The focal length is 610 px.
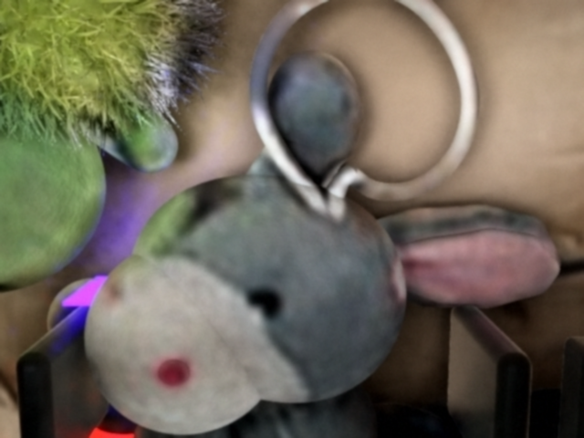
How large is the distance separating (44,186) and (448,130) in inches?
2.56

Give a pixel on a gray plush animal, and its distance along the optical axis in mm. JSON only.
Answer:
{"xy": [311, 289], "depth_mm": 79}

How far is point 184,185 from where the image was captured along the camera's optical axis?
4.29 inches

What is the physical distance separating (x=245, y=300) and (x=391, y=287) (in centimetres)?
2.1

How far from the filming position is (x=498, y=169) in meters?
0.10

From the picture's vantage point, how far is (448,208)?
9.6 centimetres

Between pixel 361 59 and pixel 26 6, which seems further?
pixel 361 59

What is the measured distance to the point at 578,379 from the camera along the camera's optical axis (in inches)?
2.57

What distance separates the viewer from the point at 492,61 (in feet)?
0.34

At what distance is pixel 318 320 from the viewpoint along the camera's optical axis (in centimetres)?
7.9

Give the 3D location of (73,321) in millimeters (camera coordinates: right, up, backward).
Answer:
(-32, -15, -91)

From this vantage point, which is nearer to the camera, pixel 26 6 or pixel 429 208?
pixel 26 6

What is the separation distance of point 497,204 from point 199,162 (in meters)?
0.05

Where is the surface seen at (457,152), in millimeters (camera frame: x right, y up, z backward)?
(25, 10, -93)

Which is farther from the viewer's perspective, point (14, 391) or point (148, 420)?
point (14, 391)

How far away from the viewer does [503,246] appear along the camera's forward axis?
0.09 meters

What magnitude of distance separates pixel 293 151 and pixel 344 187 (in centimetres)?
1.0

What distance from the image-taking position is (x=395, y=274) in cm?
8.7
